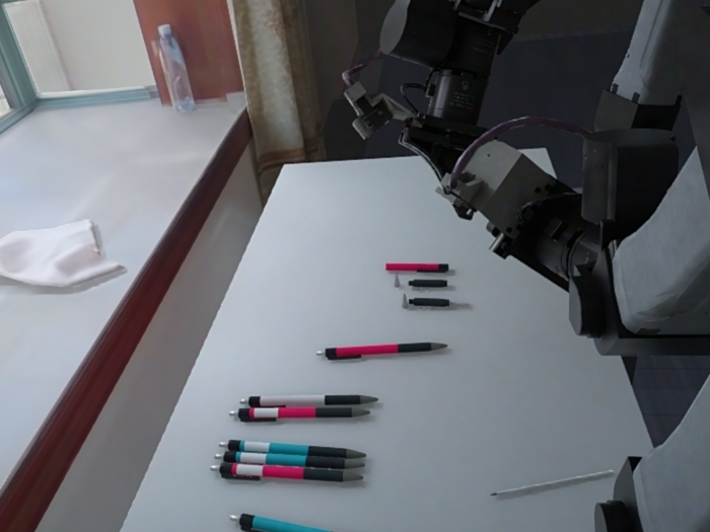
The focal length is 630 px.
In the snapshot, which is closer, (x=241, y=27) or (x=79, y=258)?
(x=79, y=258)

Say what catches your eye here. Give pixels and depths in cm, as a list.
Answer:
- clear water bottle (179, 86): 171.3 cm
- white cloth (42, 252): 113.7 cm
- teal pen (335, 461): 57.4 cm

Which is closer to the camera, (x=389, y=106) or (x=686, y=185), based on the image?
(x=686, y=185)

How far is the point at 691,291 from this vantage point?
0.317m

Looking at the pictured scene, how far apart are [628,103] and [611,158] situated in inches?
16.36

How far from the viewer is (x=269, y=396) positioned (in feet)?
2.120

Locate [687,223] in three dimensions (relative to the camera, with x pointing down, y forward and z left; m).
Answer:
(-0.019, 0.296, -0.147)

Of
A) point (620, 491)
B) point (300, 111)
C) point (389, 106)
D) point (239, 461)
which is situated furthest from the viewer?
point (300, 111)

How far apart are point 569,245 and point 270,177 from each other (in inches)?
55.13

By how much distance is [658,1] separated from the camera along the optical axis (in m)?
0.743

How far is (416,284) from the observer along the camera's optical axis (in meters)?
0.787

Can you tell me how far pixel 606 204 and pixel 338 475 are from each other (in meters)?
0.314

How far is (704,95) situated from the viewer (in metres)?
0.214

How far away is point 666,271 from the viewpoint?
32.7 cm

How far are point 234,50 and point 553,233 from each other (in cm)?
127.1

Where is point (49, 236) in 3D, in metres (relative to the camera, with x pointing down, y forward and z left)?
(-0.057, 1.190, 0.600)

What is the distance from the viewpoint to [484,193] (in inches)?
20.53

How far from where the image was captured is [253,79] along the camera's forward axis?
166.6cm
